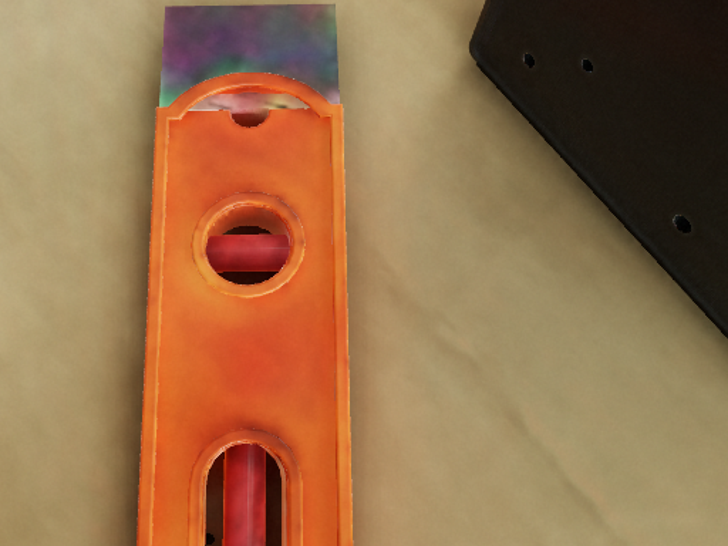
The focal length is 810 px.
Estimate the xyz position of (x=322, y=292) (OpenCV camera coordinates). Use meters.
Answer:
(-0.009, 0.004, 0.167)

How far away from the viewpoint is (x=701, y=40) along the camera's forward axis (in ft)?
0.49

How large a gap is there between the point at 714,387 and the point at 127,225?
137mm

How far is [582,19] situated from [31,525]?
15.1 centimetres

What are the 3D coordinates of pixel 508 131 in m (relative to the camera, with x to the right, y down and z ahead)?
(0.034, -0.033, 0.204)

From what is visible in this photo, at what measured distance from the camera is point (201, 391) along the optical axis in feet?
0.52

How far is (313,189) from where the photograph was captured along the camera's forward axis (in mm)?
175

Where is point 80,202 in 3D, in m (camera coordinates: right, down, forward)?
(-0.066, -0.016, 0.185)

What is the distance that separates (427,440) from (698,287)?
69 mm

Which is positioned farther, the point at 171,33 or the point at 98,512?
the point at 171,33

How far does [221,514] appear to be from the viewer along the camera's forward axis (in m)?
0.16

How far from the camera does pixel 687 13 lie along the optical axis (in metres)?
0.15

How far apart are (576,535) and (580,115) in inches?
3.56

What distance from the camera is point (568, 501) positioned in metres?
0.17

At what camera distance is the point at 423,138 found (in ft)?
0.66

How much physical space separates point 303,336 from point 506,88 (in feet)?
0.27

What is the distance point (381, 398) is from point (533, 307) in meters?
0.04

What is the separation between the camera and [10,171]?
0.19 metres

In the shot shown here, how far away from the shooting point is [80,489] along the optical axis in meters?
0.16
